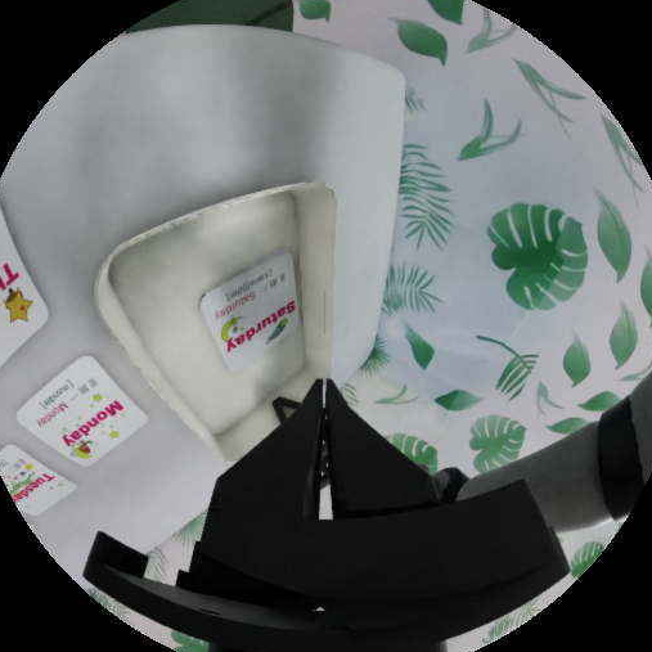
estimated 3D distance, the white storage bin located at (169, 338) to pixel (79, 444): 14.1 cm
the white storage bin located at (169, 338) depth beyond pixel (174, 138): 6.7 cm
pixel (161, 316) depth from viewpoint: 15.4 cm
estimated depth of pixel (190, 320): 17.6 cm
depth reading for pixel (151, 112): 7.8 cm
